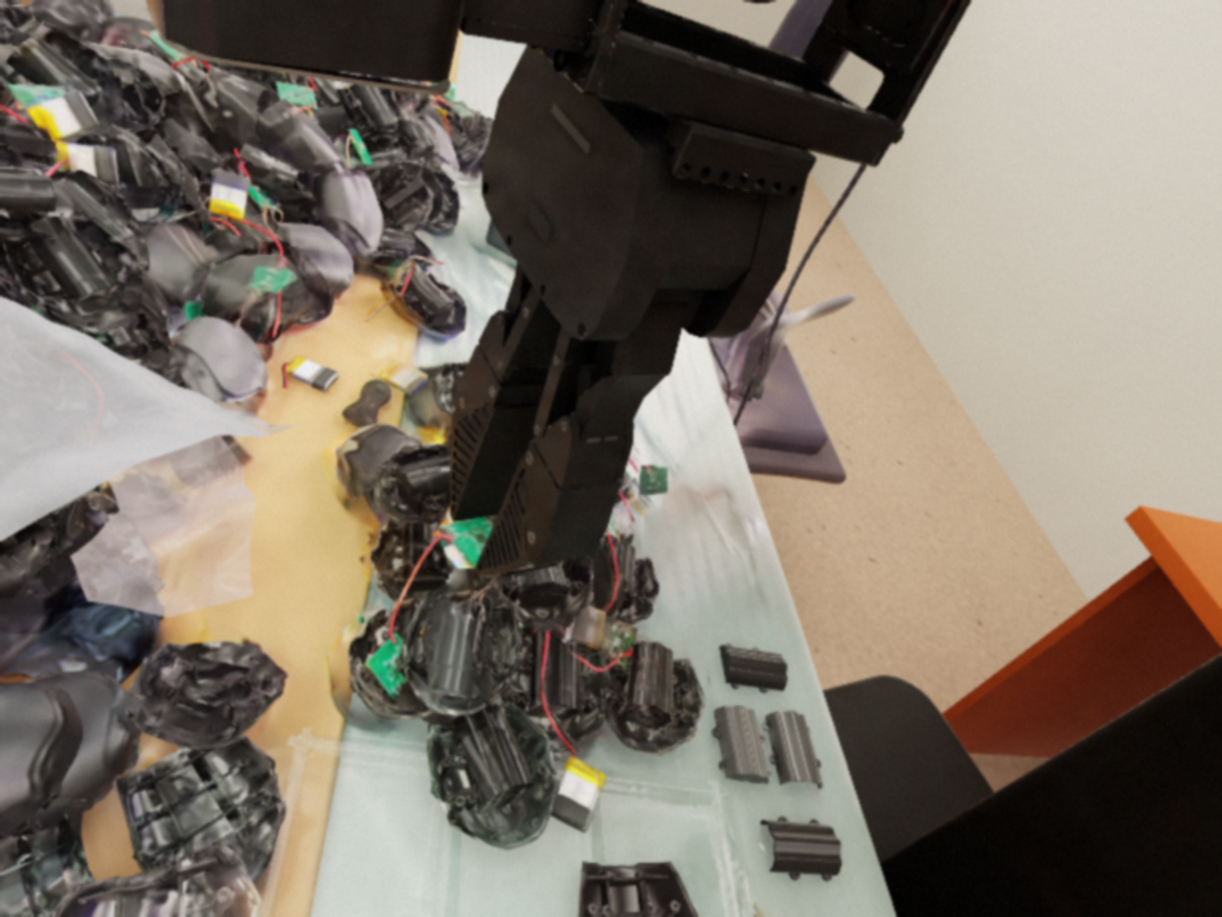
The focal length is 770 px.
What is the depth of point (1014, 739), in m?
1.435
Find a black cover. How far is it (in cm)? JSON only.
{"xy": [805, 855], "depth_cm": 37.2}
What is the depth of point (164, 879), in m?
0.254
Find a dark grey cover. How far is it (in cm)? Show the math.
Pixel: (732, 744)
Edges: (731, 706), (748, 781)
Span in the image = √((748 - 731)² + (781 - 706)²) = 77 px
Physical span ≈ 3.8 cm
Distance = focal length · physical span / span in the image = 770 · 3.8 / 77 = 38.0 cm
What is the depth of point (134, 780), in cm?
28.4
